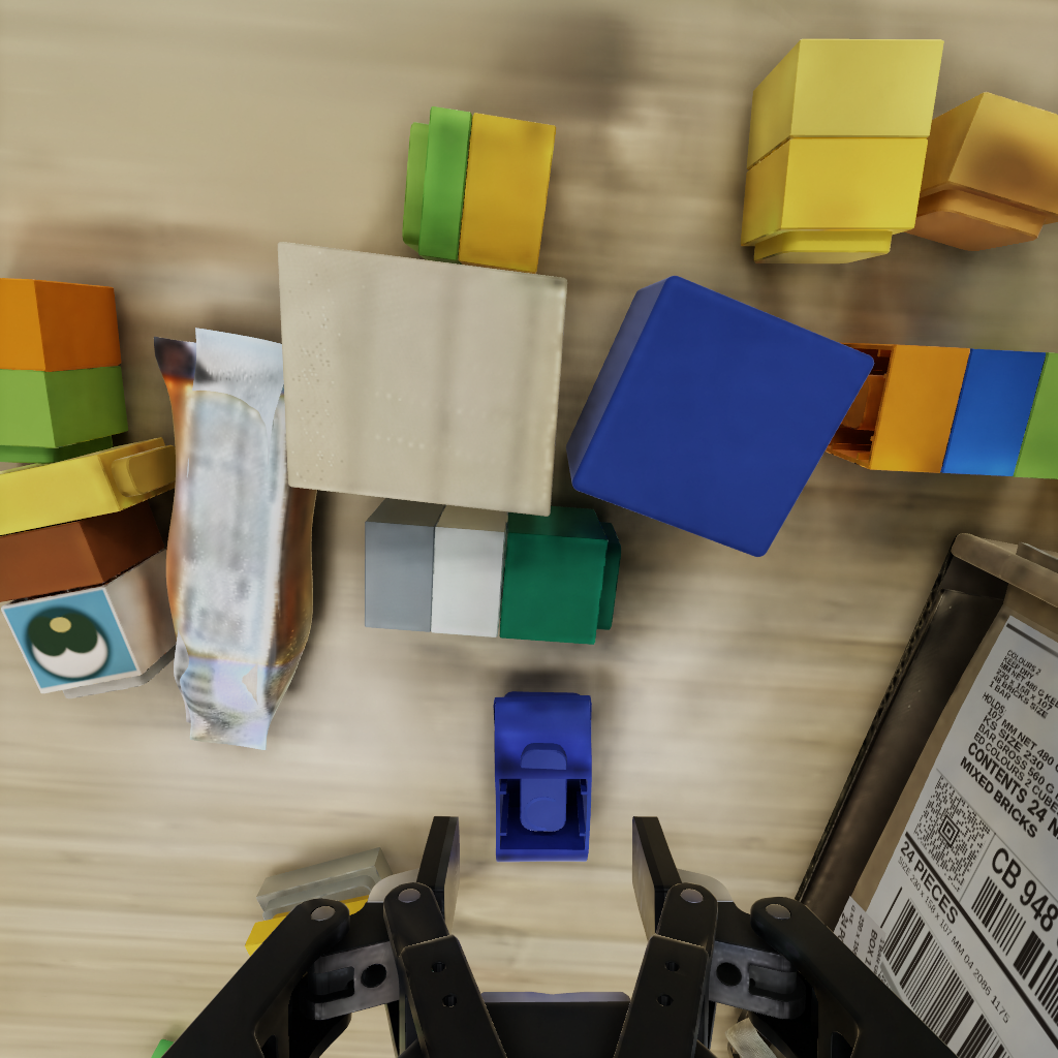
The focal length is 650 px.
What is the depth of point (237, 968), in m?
0.264
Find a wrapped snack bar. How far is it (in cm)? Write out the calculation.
Position in the image: (231, 555)
Opposite edges: (231, 333), (252, 747)
Span in pixels = √((252 − 231)² + (747 − 333)²) = 415 px
True span ≈ 13.0 cm
Distance from the camera = focal length × true span / span in pixels = 650 × 13.0 / 415 = 20.4 cm
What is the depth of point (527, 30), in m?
0.170
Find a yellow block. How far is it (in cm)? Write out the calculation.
Position in the image: (840, 95)
Opposite edges: (749, 143), (925, 157)
Span in pixels = √((925 − 749)² + (157 − 143)²) = 177 px
True span ≈ 4.3 cm
Distance from the camera = focal length × true span / span in pixels = 650 × 4.3 / 177 = 15.8 cm
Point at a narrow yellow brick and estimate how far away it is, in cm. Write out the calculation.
Position in the image: (123, 479)
Opposite edges: (80, 456), (93, 516)
Span in pixels = √((93 − 80)² + (516 − 456)²) = 61 px
True span ≈ 1.6 cm
Distance from the camera = focal length × true span / span in pixels = 650 × 1.6 / 61 = 17.0 cm
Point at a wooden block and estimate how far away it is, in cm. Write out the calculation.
Position in the image: (452, 350)
Opposite edges: (283, 363), (558, 395)
Span in pixels = √((558 − 283)² + (395 − 363)²) = 277 px
True span ≈ 6.2 cm
Distance from the camera = focal length × true span / span in pixels = 650 × 6.2 / 277 = 14.5 cm
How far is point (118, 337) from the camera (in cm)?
19.2
